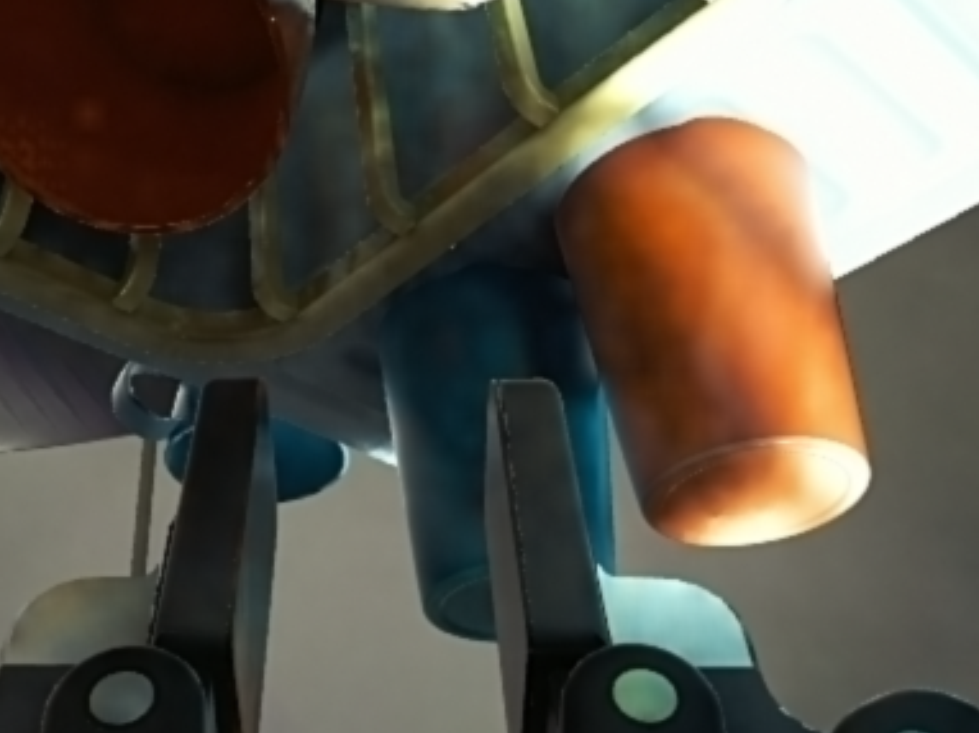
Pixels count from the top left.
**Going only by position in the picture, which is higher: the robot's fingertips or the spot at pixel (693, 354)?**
the spot at pixel (693, 354)

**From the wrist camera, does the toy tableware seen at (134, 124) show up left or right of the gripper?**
left

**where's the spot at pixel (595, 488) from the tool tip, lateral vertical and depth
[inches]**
1.4 inches to the right / 1.7 inches down / 1.6 inches forward

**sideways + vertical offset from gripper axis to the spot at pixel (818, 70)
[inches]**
2.5 inches to the right / 0.8 inches up

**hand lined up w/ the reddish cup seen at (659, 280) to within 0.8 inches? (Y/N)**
N

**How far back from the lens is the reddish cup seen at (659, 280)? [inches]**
6.6 inches

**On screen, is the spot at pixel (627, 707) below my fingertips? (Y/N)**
Y

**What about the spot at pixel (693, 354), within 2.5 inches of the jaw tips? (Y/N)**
Y

